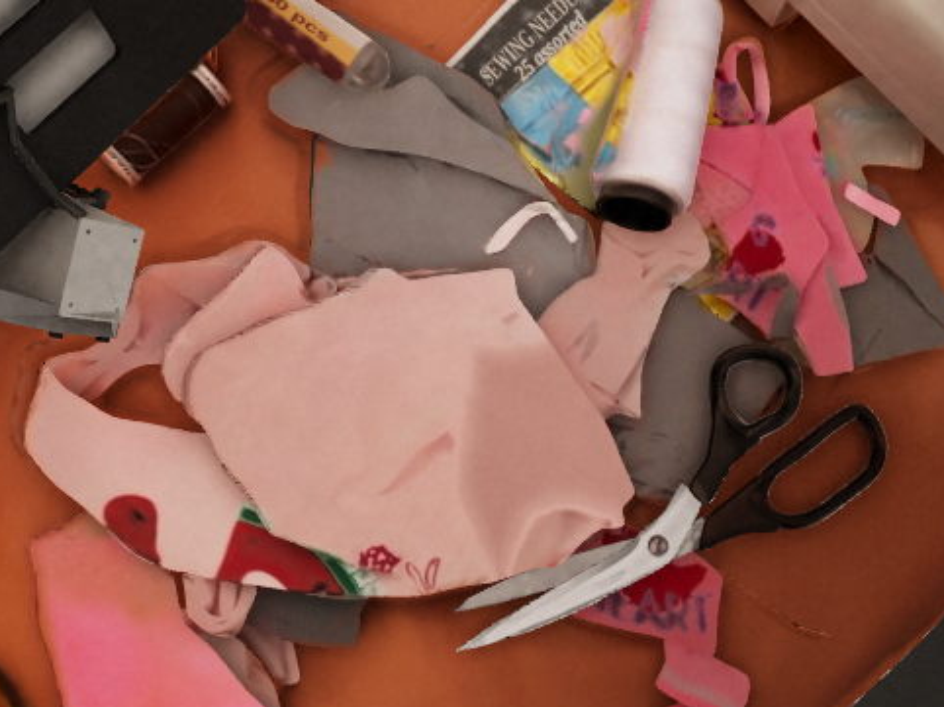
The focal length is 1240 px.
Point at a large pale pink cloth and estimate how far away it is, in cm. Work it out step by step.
Location: (328, 474)
Edge pixels: (47, 476), (612, 438)
Size in the image = √((612 - 47)² + (476 - 438)²) = 566 px
Real size ≈ 23.2 cm
Distance from the camera = focal length × real size / size in the image = 1240 × 23.2 / 566 = 50.8 cm
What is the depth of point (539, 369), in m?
0.528
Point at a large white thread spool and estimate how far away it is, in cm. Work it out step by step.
Location: (649, 143)
Edge pixels: (613, 103), (706, 121)
Size in the image = √((706 - 613)² + (121 - 103)²) = 95 px
Real size ≈ 4.2 cm
Distance from the camera = focal length × real size / size in the image = 1240 × 4.2 / 95 = 54.8 cm
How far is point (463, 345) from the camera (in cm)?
52.0
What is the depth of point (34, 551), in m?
0.501
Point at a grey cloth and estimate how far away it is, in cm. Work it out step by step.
Location: (410, 140)
Edge pixels: (276, 83), (554, 299)
Size in the image = √((554 - 276)² + (299 - 83)²) = 352 px
Real size ≈ 15.3 cm
Distance from the camera = focal length × real size / size in the image = 1240 × 15.3 / 352 = 53.9 cm
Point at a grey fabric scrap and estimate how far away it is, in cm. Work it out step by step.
Location: (905, 294)
Edge pixels: (876, 233), (909, 354)
Size in the image = √((909 - 876)² + (354 - 233)²) = 125 px
Real size ≈ 5.8 cm
Distance from the camera = focal length × real size / size in the image = 1240 × 5.8 / 125 = 57.5 cm
